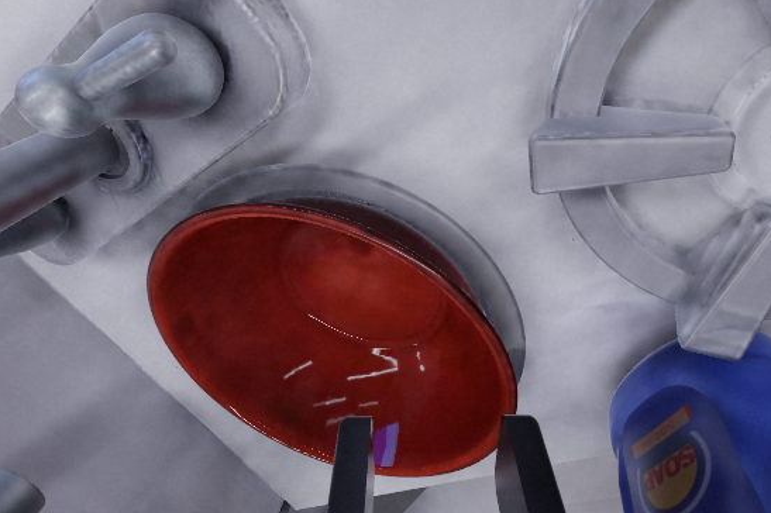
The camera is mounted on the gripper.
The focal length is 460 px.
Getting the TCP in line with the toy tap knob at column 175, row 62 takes 0.07 m left and 0.07 m up.
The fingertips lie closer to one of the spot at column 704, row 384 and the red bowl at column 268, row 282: the spot at column 704, row 384.
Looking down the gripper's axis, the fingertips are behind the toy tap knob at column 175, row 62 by 0.06 m.
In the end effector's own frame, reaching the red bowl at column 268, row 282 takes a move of 0.08 m left, 0.05 m down and 0.13 m forward.
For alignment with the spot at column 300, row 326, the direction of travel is left.
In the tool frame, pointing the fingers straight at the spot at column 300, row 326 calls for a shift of 0.06 m left and 0.08 m down.
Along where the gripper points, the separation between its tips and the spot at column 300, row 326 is 0.13 m.
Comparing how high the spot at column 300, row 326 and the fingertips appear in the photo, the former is higher.
